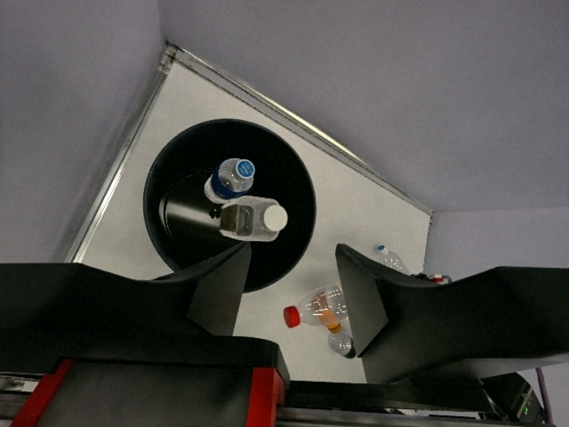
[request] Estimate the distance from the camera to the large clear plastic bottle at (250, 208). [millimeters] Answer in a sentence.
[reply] The large clear plastic bottle at (250, 208) sits 320 mm from the camera.
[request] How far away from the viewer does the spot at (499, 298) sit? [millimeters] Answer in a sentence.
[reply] From where the picture was taken, the spot at (499, 298) is about 33 mm away.
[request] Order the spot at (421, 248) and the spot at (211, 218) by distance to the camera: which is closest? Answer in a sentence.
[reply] Measured from the camera, the closer of the spot at (421, 248) and the spot at (211, 218) is the spot at (211, 218).
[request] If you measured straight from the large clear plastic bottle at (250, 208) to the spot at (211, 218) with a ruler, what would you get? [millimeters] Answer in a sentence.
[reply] The distance from the large clear plastic bottle at (250, 208) to the spot at (211, 218) is 194 mm.
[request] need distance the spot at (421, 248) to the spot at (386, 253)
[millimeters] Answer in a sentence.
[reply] The segment joining the spot at (421, 248) and the spot at (386, 253) has a length of 306 mm.
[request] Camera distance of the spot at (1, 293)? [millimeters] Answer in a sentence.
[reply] The spot at (1, 293) appears at a camera distance of 35 mm.
